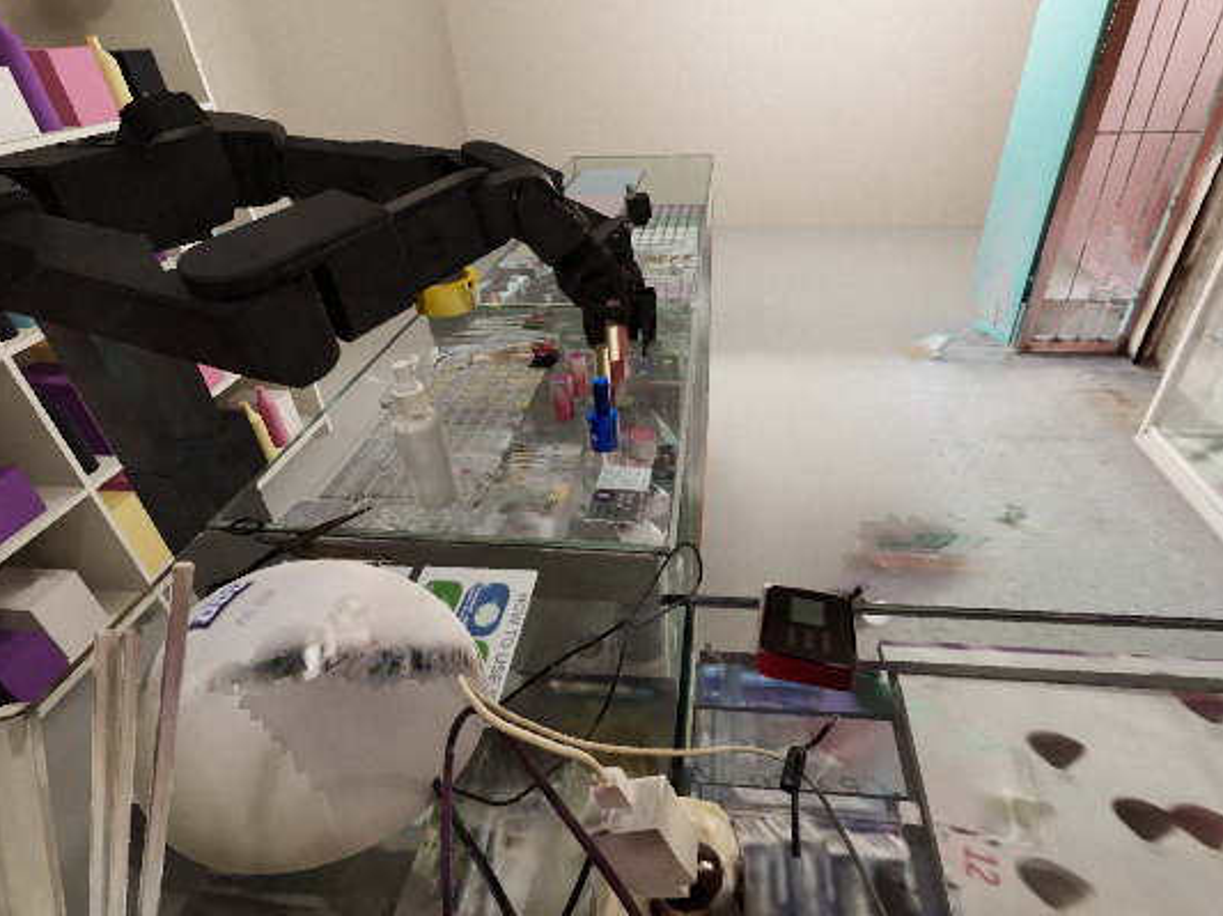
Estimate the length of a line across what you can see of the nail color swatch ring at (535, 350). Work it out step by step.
Physical size ≈ 12.3 cm
Edge pixels: (470, 354), (559, 354)
Size in the image = 559 − 470 = 89 px
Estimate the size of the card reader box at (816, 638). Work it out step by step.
Physical size ≈ 6.9 cm
Edge pixels: (757, 628), (855, 645)
Size in the image = √((855 − 757)² + (645 − 628)²) = 99 px
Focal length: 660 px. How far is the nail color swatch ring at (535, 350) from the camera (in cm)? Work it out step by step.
Distance from the camera = focal length × physical size ÷ size in the image = 660 × 12.3 ÷ 89 = 91.2 cm
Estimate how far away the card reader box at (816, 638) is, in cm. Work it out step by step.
Distance from the camera = focal length × physical size ÷ size in the image = 660 × 6.9 ÷ 99 = 46.0 cm
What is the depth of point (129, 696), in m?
0.289
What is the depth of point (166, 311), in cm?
52.1
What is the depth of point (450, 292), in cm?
102.8
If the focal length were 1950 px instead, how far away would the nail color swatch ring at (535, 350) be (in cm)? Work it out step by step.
Distance from the camera = focal length × physical size ÷ size in the image = 1950 × 12.3 ÷ 89 = 269.5 cm
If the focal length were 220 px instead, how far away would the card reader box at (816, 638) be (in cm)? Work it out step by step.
Distance from the camera = focal length × physical size ÷ size in the image = 220 × 6.9 ÷ 99 = 15.3 cm
